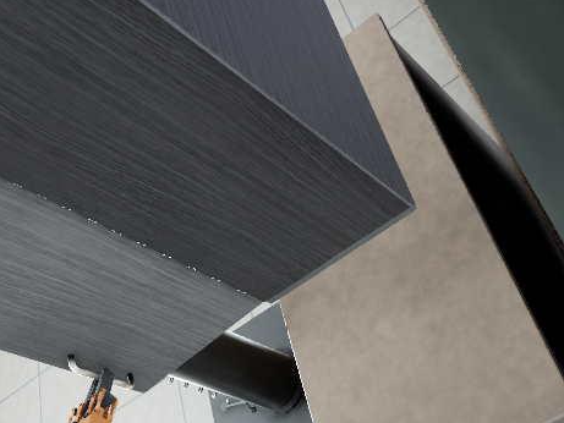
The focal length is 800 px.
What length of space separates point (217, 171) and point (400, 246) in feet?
2.316

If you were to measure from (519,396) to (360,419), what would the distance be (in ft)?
1.061

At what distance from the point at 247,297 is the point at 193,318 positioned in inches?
3.72

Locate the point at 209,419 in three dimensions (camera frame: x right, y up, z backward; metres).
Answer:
(-0.260, -0.753, -2.880)

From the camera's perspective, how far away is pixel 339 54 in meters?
1.384

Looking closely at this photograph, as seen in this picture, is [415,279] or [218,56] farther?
[415,279]

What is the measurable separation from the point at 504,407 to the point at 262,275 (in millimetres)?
499

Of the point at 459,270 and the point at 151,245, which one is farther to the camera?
the point at 459,270

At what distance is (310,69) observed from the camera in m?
1.178

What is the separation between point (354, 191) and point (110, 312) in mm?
421

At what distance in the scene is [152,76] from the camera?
899 millimetres

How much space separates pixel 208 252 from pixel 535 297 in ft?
2.506

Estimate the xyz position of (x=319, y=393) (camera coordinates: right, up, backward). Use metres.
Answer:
(0.078, -0.373, -1.642)

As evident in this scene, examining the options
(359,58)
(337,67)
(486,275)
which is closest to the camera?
(337,67)

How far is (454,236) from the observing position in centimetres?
158.6

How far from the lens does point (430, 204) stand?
5.418ft

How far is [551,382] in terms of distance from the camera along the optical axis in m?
1.358

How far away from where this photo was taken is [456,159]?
178.5 cm

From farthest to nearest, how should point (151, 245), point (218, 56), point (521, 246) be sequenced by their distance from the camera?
point (521, 246) → point (151, 245) → point (218, 56)

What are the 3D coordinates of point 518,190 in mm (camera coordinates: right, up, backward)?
(668, 61, -2269)

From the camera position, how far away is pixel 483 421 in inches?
55.28

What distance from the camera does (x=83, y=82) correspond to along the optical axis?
88.2cm

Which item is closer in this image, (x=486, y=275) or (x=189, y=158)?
(x=189, y=158)
